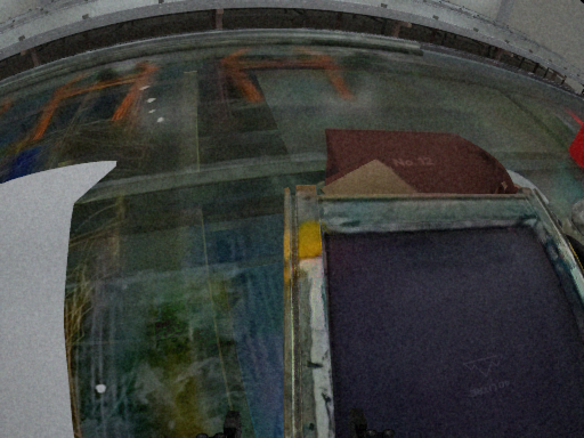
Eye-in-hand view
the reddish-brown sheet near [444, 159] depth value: 512 millimetres
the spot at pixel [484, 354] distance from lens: 241 millimetres
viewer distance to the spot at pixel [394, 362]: 248 millimetres
